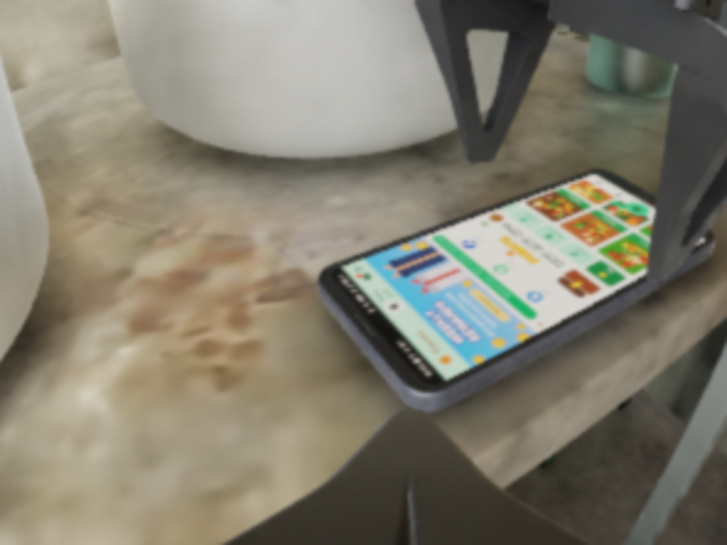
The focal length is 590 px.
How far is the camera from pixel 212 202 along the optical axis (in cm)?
30.4

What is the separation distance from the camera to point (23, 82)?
0.616 meters

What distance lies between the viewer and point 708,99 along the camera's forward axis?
0.404 feet

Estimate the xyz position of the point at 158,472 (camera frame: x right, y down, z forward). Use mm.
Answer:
(-65, 63, 173)

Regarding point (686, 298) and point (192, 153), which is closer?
point (686, 298)

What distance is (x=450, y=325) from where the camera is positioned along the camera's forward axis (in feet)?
0.664

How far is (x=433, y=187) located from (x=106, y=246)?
169 millimetres

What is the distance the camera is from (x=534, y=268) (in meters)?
0.225

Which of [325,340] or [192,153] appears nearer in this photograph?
[325,340]

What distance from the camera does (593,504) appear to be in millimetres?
1089

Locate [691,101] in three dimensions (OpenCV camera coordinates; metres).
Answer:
(0.082, -0.044, 0.129)

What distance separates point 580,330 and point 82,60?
0.676 meters

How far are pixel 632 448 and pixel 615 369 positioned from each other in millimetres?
1171

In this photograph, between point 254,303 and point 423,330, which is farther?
point 254,303

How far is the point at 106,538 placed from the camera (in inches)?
6.03

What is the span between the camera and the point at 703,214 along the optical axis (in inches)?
6.72

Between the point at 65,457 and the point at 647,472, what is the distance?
1.247 meters
